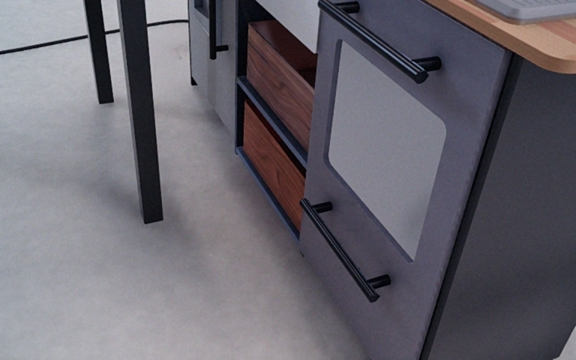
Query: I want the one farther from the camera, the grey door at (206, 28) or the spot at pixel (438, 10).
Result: the grey door at (206, 28)
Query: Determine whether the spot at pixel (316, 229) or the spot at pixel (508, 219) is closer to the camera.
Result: the spot at pixel (508, 219)
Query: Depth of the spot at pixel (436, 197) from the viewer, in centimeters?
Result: 60.2 centimetres
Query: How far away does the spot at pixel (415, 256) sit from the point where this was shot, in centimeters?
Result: 66.1 centimetres
